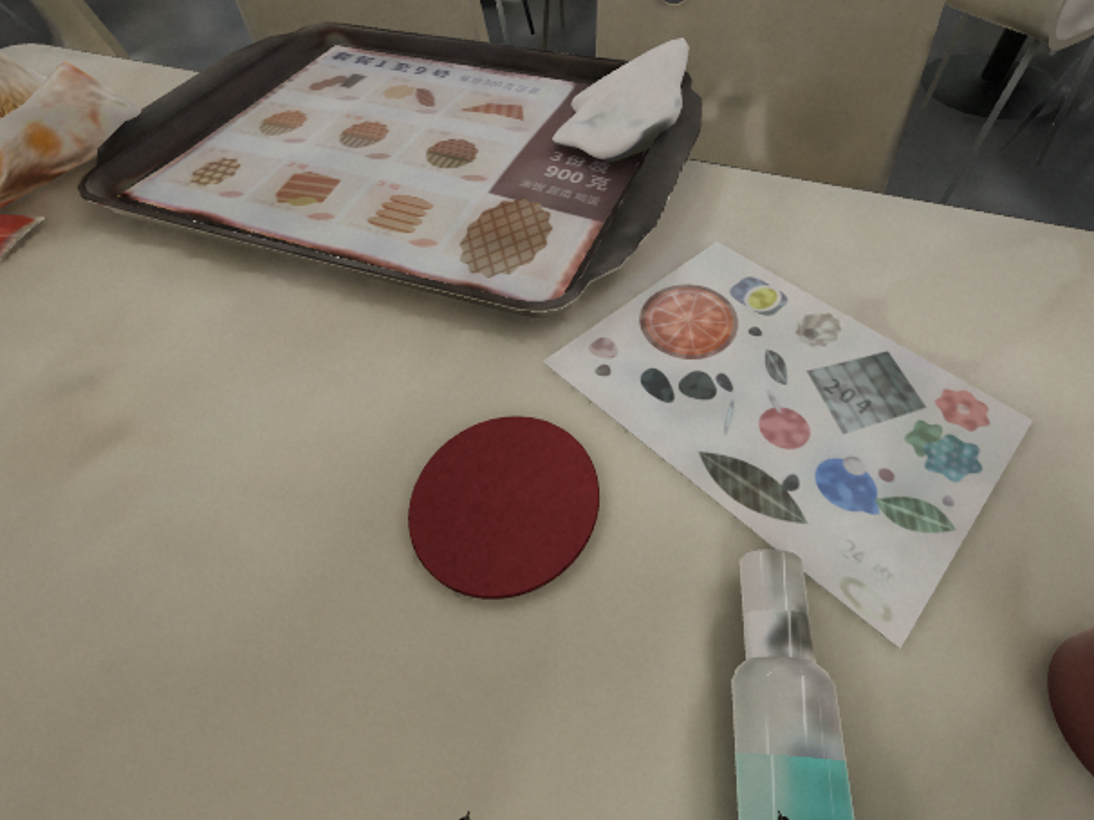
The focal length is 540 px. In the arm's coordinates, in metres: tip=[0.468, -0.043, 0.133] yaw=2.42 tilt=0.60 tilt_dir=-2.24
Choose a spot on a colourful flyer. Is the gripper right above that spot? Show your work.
Colourful flyer: at (746, 389)
Going straight down, the gripper lands at: (627, 789)
Gap right in the image ≈ 0.068 m
Gap up in the image ≈ 0.173 m
Image right, in the arm's axes = (cos(yaw), sin(yaw)) = (cos(2.42), sin(2.42)) = (-0.751, 0.661)
Image up, in the arm's axes = (-sin(yaw), cos(yaw)) = (-0.661, -0.751)
Move = gap right × image right + gap up × image up = 0.068 × (-0.751, 0.661) + 0.173 × (-0.661, -0.751) = (-0.165, -0.085) m
Target = tip + move = (0.468, -0.043) + (-0.165, -0.085) = (0.303, -0.128) m
Length of the move = √((-0.165)² + (-0.085)²) = 0.186 m
Lined up (within 0.02 m)? 0.186 ≥ 0.02, so no
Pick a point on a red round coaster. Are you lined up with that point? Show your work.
Red round coaster: at (506, 519)
Going straight down, the gripper lands at: (627, 789)
Gap right in the image ≈ -0.054 m
Gap up in the image ≈ 0.101 m
Image right, in the arm's axes = (cos(yaw), sin(yaw)) = (cos(2.42), sin(2.42)) = (-0.751, 0.661)
Image up, in the arm's axes = (-sin(yaw), cos(yaw)) = (-0.661, -0.751)
Move = gap right × image right + gap up × image up = -0.054 × (-0.751, 0.661) + 0.101 × (-0.661, -0.751) = (-0.026, -0.112) m
Target = tip + move = (0.468, -0.043) + (-0.026, -0.112) = (0.442, -0.155) m
Length of the move = √((-0.026)² + (-0.112)²) = 0.115 m
Lined up (within 0.02 m)? 0.115 ≥ 0.02, so no
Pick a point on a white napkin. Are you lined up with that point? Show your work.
White napkin: at (656, 74)
Going straight down, the gripper lands at: (627, 789)
Gap right in the image ≈ 0.031 m
Gap up in the image ≈ 0.433 m
Image right, in the arm's axes = (cos(yaw), sin(yaw)) = (cos(2.42), sin(2.42)) = (-0.751, 0.661)
Image up, in the arm's axes = (-sin(yaw), cos(yaw)) = (-0.661, -0.751)
Move = gap right × image right + gap up × image up = 0.031 × (-0.751, 0.661) + 0.433 × (-0.661, -0.751) = (-0.309, -0.305) m
Target = tip + move = (0.468, -0.043) + (-0.309, -0.305) = (0.159, -0.348) m
Length of the move = √((-0.309)² + (-0.305)²) = 0.434 m
Lined up (within 0.02 m)? 0.434 ≥ 0.02, so no
